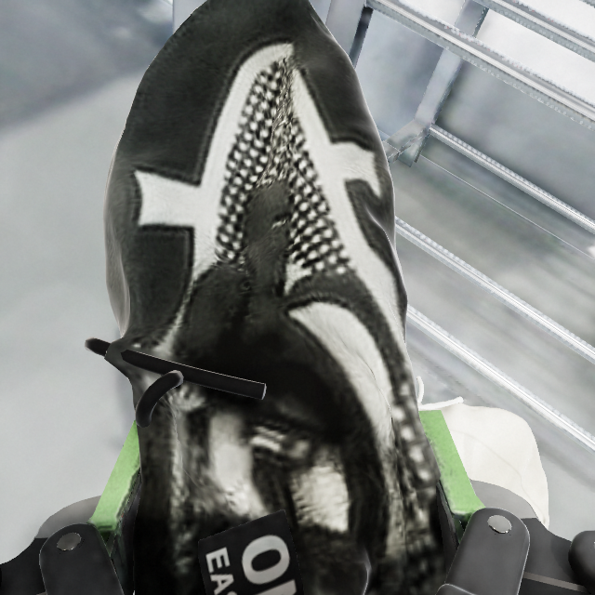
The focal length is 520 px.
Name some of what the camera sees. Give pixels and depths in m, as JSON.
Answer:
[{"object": "metal shoe rack", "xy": [507, 69], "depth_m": 0.220}]

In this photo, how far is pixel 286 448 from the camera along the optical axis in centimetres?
13.4

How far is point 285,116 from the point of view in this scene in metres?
0.177

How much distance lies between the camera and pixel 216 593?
0.294 feet

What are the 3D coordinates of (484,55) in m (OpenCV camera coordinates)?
(0.080, -0.103, 0.222)

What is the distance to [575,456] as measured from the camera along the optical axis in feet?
1.143

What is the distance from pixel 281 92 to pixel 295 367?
0.105m

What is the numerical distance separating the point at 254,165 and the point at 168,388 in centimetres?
9.1

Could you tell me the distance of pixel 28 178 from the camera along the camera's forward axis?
0.399 meters

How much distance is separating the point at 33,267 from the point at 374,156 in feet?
0.883

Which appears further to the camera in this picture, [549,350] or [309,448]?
[549,350]

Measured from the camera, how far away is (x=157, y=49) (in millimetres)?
543

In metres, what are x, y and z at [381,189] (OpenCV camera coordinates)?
(0.028, -0.035, 0.171)

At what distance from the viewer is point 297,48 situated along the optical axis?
18.8 cm

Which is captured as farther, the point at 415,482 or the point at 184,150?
the point at 184,150

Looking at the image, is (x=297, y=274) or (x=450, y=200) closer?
(x=297, y=274)

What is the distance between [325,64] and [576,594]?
169 millimetres

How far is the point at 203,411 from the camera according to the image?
0.136m
